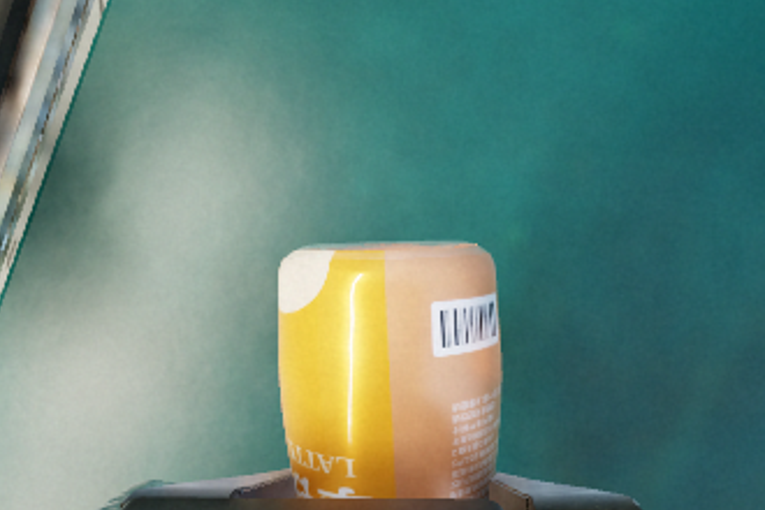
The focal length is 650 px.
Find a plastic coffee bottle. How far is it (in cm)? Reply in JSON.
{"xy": [418, 323], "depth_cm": 14.3}
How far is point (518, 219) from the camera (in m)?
0.283
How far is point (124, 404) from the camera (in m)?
0.289
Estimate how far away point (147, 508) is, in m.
0.110
